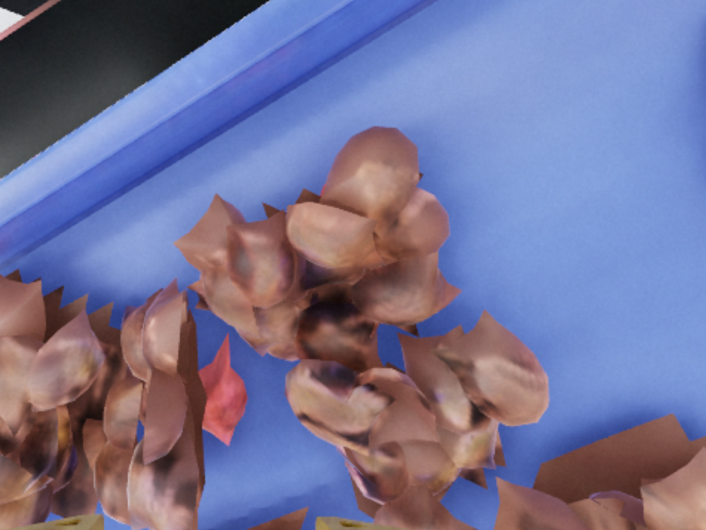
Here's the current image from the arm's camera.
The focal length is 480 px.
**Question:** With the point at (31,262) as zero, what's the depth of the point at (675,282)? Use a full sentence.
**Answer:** The camera's distance to the point at (675,282) is greater than its distance to the point at (31,262) by 3.0 cm.

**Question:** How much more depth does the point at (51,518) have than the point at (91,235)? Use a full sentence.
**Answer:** Measured from the camera, the point at (51,518) sits behind the point at (91,235) by 3.6 cm.

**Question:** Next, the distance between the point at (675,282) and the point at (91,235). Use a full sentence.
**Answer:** The actual distance between the point at (675,282) and the point at (91,235) is close to 22.0 cm.

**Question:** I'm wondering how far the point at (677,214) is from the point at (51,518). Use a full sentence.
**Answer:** The actual distance between the point at (51,518) and the point at (677,214) is close to 28.6 cm.

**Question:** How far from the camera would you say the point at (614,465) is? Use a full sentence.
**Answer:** Judging by eye, the point at (614,465) is 22.6 cm from the camera.

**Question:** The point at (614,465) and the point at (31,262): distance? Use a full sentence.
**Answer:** The distance from the point at (614,465) to the point at (31,262) is 23.5 cm.

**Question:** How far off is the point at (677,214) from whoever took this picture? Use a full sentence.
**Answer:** The camera sees the point at (677,214) at a depth of 21.3 cm.

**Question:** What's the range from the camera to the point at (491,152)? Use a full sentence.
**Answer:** The distance from the camera to the point at (491,152) is 19.9 cm.

